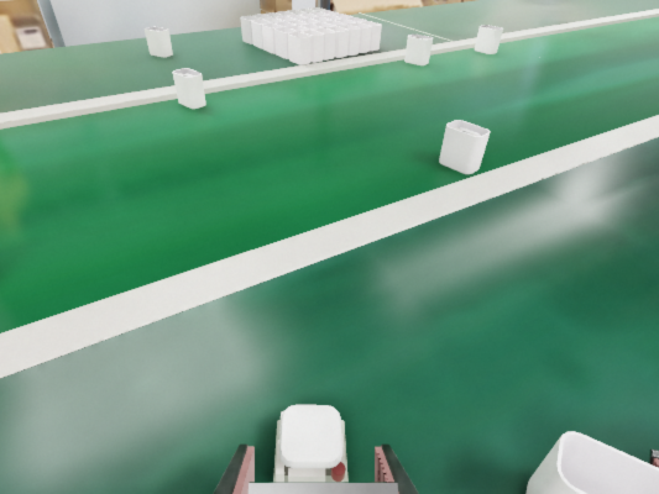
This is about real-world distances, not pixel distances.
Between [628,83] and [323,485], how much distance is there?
0.900 meters

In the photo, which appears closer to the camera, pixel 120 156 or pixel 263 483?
pixel 263 483

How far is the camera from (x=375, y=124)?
0.583 meters

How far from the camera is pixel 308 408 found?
8.67 inches

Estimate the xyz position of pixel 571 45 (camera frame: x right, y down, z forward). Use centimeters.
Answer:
(52.5, -44.0, 94.5)

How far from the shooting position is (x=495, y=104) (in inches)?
25.69

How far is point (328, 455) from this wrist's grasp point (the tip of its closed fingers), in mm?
9

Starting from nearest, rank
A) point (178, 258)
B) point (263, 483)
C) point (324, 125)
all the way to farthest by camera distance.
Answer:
point (263, 483) < point (178, 258) < point (324, 125)

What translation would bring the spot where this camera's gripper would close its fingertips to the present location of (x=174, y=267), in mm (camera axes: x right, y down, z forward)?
(-121, -83, 147)

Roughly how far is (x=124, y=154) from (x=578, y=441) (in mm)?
505

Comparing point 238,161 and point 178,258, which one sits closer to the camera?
point 178,258

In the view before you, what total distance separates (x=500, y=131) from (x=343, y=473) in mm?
505

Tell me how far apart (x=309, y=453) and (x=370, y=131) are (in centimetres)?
44.6

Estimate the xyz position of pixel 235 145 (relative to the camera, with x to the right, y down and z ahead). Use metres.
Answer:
(-0.118, -0.127, 0.521)

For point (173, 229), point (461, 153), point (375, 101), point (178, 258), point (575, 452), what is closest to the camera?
point (575, 452)

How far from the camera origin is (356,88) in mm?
696

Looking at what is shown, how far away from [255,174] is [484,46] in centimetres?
65.4

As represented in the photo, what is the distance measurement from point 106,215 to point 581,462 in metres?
0.405

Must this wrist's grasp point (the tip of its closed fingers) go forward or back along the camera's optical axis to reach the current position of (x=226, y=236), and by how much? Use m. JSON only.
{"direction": "forward", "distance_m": 0.182}

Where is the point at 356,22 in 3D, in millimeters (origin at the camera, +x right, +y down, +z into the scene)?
(53, -449, 847)

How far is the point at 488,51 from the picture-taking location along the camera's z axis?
2.846 feet

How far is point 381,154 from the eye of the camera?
51.1 cm

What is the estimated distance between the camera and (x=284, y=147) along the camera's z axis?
52.0 centimetres

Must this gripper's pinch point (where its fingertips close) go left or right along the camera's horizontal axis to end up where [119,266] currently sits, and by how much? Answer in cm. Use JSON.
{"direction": "left", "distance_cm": 16.7}

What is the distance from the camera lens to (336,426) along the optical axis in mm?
213

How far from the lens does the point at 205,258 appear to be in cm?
35.2

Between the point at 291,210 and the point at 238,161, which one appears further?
the point at 238,161
